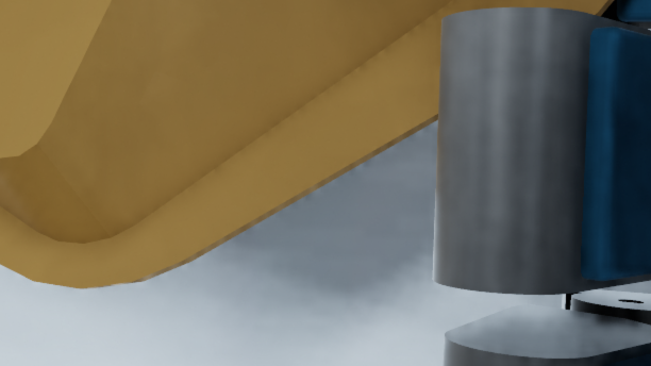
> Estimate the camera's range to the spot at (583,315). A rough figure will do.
9 cm
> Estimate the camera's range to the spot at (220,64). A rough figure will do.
11 cm
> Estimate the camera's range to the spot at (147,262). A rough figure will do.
11 cm
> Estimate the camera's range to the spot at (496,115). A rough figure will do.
7 cm
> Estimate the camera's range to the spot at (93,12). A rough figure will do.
11 cm
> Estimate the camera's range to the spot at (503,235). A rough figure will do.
7 cm
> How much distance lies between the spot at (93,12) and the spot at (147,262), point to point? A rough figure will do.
3 cm
